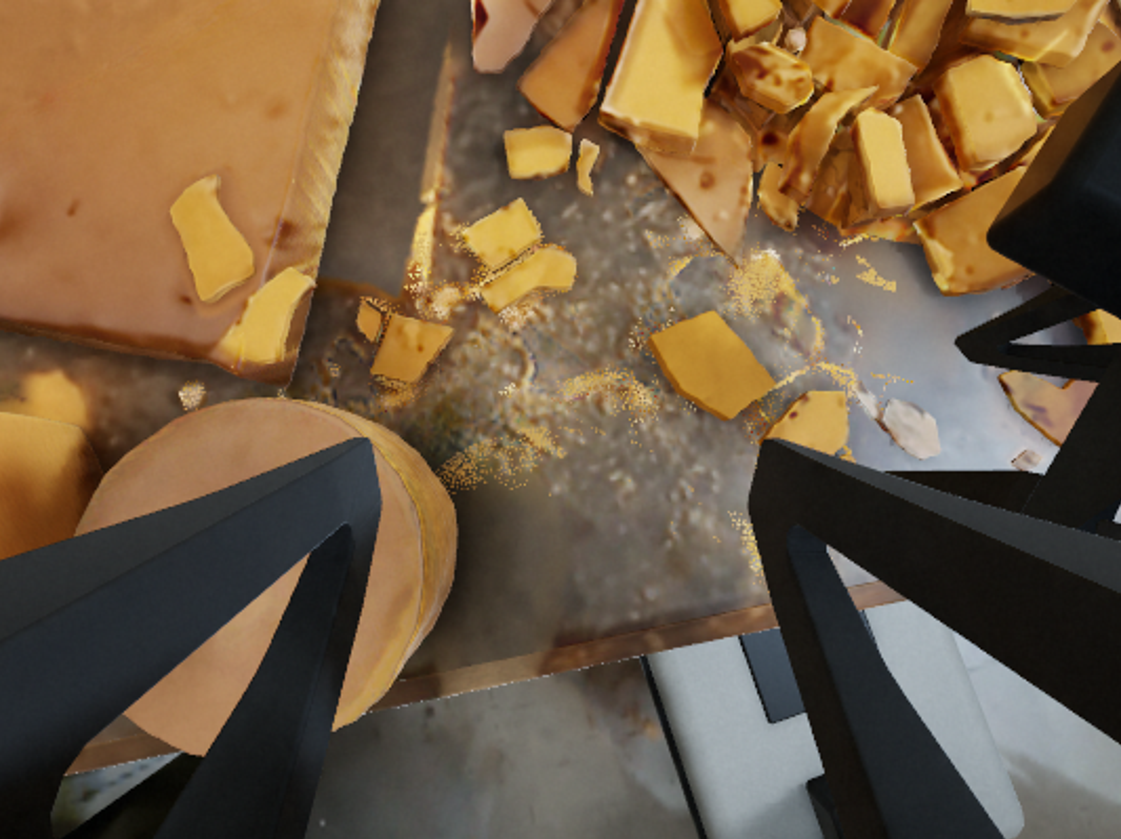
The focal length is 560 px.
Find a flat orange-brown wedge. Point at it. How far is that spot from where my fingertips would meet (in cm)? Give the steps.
Where the fingertips would meet: at (565, 470), depth ≈ 9.4 cm
Flat orange-brown wedge: at (583, 43), depth ≈ 31.3 cm
Ahead = object depth - fingertip depth = 31.3 - 9.4 = 21.9 cm
Right of the fingertips ≈ 2.0 cm
Down from the fingertips ≈ -21.8 cm
Distance = sqrt(ahead^2 + right^2 + down^2) = sqrt(21.9^2 + 2.0^2 + (-21.8)^2) = 31.0 cm
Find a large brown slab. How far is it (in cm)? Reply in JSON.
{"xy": [74, 108], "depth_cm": 26.0}
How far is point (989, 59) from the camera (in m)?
0.28
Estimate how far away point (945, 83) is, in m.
0.28
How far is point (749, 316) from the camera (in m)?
0.30
